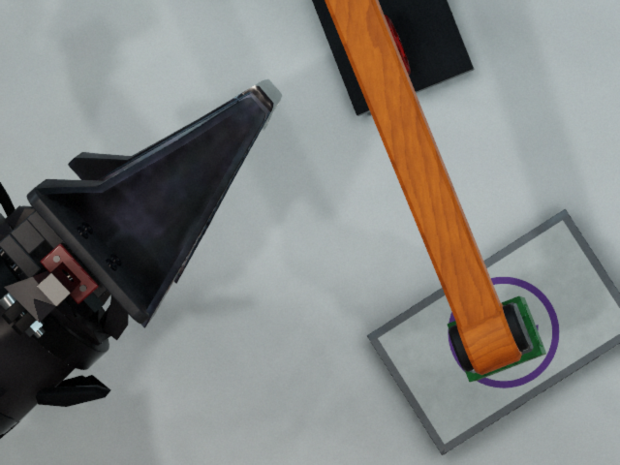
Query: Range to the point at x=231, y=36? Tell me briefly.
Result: 101.9 cm from the camera.
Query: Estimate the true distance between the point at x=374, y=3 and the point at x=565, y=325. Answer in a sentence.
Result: I'd say 20.1 cm.
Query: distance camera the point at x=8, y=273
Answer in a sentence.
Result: It's roughly 84.0 cm from the lens.
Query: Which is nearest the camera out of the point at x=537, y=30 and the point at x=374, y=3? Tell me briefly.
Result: Should be the point at x=374, y=3.
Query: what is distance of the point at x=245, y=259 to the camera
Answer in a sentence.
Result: It's about 101.4 cm away.
